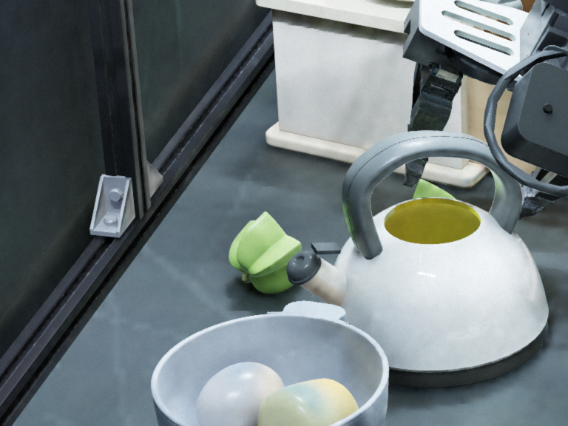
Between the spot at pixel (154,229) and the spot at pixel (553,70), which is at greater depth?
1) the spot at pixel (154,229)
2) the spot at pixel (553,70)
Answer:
1
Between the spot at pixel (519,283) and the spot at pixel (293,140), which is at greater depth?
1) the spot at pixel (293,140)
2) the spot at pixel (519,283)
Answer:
1
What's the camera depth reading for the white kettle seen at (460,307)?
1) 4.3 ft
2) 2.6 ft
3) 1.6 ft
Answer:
1
